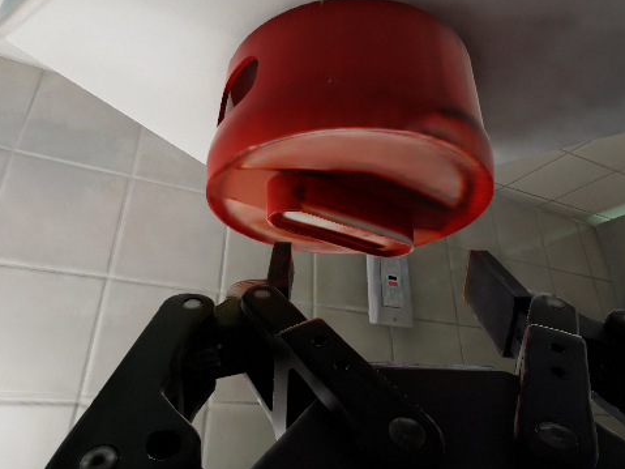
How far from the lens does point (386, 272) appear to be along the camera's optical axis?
1.832 ft

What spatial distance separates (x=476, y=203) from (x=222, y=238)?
0.343 metres

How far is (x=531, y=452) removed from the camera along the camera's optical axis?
0.239 ft

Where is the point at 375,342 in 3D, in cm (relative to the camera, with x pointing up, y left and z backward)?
(-12.6, -7.4, -52.2)

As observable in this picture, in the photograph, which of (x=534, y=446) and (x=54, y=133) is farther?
(x=54, y=133)

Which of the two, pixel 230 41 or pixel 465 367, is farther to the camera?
pixel 230 41

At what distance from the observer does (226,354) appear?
117 millimetres

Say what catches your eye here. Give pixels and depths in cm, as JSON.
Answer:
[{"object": "red lidded container", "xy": [393, 105], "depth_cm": 13.4}]

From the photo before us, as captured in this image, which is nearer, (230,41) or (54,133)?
(230,41)

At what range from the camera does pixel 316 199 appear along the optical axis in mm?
162

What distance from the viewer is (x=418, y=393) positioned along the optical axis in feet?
0.298

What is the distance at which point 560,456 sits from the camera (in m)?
0.071

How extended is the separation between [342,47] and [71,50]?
0.123 metres

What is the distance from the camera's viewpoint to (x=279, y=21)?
15.9 centimetres

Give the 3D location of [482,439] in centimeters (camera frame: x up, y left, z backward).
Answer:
(-3.7, -3.1, -8.1)

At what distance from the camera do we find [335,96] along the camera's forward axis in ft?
0.439

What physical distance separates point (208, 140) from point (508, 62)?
0.160 m
